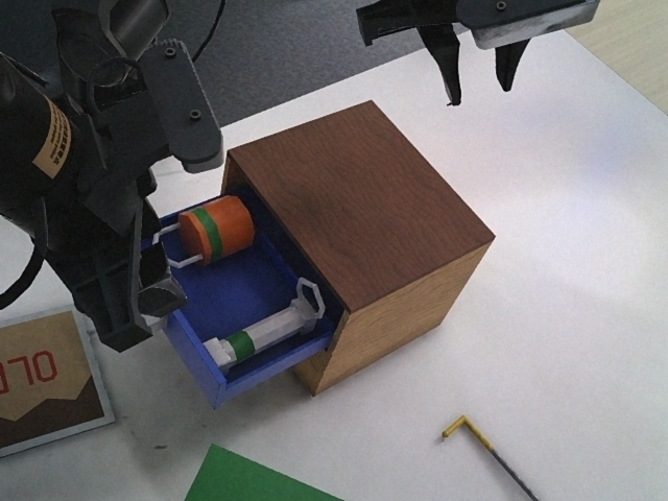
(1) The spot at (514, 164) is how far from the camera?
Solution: 0.890 m
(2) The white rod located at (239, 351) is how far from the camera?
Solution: 0.560 m
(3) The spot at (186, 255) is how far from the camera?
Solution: 0.622 m
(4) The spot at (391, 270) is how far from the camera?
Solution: 0.579 m
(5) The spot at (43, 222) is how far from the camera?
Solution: 0.357 m
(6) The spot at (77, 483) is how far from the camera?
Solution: 0.575 m
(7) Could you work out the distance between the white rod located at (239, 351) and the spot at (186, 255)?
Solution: 0.105 m
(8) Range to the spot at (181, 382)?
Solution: 0.641 m
